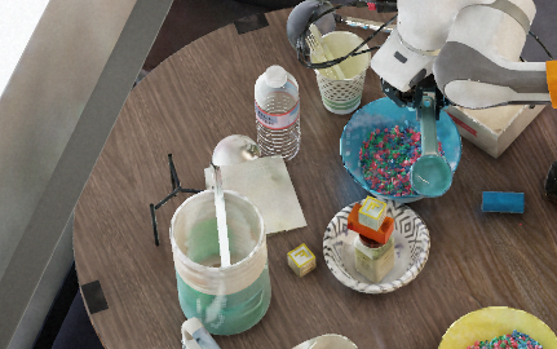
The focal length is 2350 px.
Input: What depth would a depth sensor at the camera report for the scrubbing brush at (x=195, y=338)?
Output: 3.25 m.
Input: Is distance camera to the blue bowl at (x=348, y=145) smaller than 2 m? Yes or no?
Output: No.
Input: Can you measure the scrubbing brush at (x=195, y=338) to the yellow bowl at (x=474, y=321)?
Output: 0.39 m.
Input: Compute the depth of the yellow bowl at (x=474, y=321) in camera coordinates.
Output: 3.26 m.
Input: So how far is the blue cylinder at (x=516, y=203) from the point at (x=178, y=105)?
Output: 0.53 m.
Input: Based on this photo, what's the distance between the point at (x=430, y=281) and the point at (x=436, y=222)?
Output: 0.10 m.
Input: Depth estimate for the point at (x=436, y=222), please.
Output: 3.41 m.
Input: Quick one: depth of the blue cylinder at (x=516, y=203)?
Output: 3.39 m.
